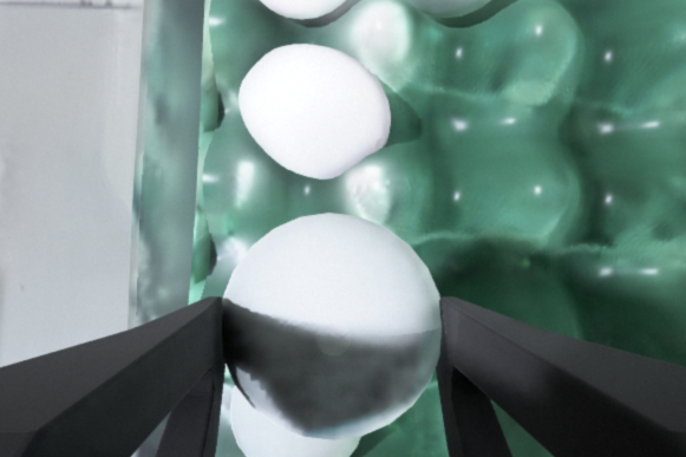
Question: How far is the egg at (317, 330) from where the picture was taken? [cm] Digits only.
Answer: 10.7

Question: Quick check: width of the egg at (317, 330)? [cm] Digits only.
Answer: 3.8

